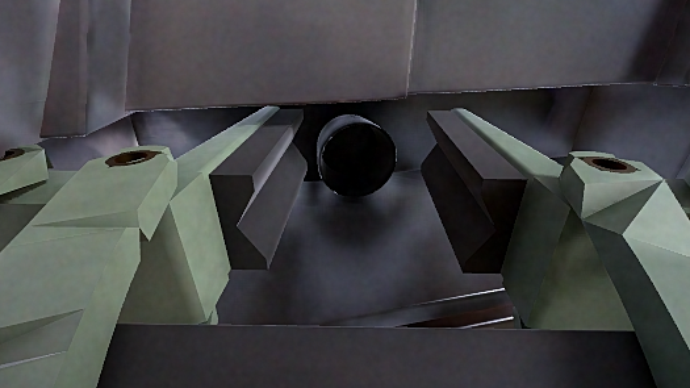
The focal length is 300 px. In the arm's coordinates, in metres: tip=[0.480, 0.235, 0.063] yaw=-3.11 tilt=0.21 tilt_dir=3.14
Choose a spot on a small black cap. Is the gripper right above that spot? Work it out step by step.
Small black cap: at (362, 172)
Spot straight below the gripper: (354, 124)
Error right in the image ≈ 0.003 m
Error up in the image ≈ -0.020 m
Image right, in the arm's axes = (cos(yaw), sin(yaw)) = (cos(-3.11), sin(-3.11)) = (-1.000, -0.032)
Image up, in the arm's axes = (-sin(yaw), cos(yaw)) = (0.032, -1.000)
Move = error right × image right + error up × image up = 0.003 × (-1.000, -0.032) + (-0.020) × (0.032, -1.000) = (-0.004, 0.020) m
Goal = tip + move = (0.480, 0.235) + (-0.004, 0.020) = (0.476, 0.255) m
Distance to move = √((-0.004)² + 0.020²) = 0.02040 m
Lined up (within 0.02 m)? 0.02040 ≥ 0.02, so no
